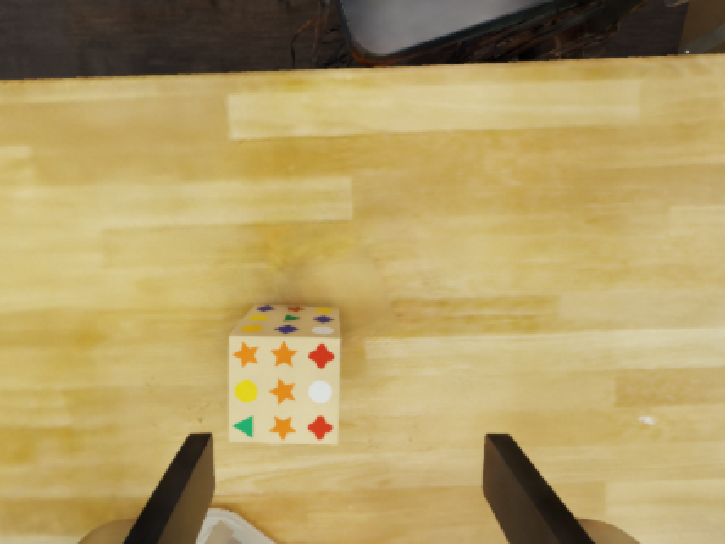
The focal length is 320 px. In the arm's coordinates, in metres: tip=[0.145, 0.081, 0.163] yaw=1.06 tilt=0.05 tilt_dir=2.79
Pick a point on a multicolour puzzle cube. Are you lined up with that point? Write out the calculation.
Multicolour puzzle cube: pixel (300, 404)
Where the gripper would land: (338, 332)
Offset right in the image ~ -0.021 m
Offset up in the image ~ -0.016 m
Image right, in the arm's axes = (cos(yaw), sin(yaw)) = (cos(1.06), sin(1.06)) = (0.489, 0.872)
Image up, in the arm's axes = (-sin(yaw), cos(yaw)) = (-0.872, 0.489)
Move = offset right * image right + offset up * image up = -0.021 * (0.489, 0.872) + (-0.016) * (-0.872, 0.489) = (0.004, -0.026) m
Goal = tip + move = (0.145, 0.081) + (0.004, -0.026) = (0.149, 0.055) m
Length of the move = sqrt(0.004**2 + (-0.026)**2) = 0.026 m
Lined up (within 0.02 m)? 0.026 >= 0.02, so no
